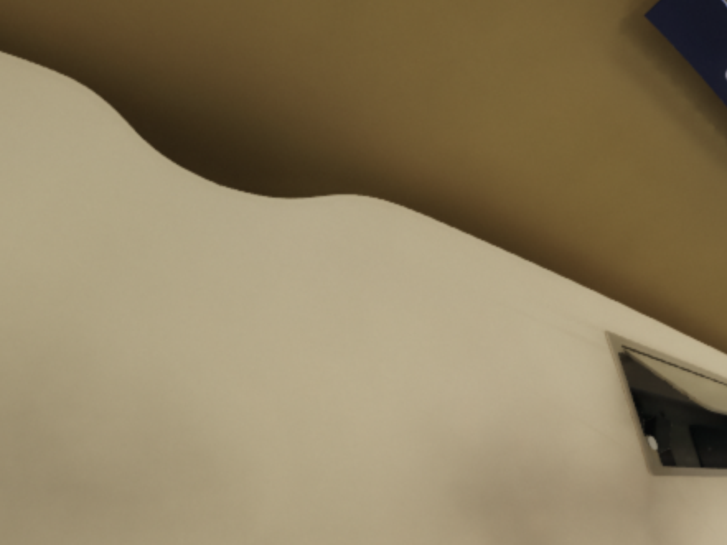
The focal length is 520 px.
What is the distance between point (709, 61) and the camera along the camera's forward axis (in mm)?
291

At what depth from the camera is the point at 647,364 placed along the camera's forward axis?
0.403 metres

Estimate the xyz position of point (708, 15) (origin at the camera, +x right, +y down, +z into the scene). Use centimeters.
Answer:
(21.9, -17.9, 26.4)

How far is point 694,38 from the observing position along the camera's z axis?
0.279 meters

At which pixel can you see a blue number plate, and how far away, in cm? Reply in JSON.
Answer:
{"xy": [704, 30], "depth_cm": 27.3}

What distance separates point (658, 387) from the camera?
496 millimetres

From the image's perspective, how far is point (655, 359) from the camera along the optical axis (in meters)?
0.455

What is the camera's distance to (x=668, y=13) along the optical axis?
269 mm

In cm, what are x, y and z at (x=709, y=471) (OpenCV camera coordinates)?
(32.4, 19.1, 39.2)

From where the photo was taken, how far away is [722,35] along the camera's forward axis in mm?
274

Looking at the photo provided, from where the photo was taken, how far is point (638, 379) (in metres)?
0.474

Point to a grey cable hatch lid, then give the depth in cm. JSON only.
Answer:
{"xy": [694, 395], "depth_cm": 35.7}
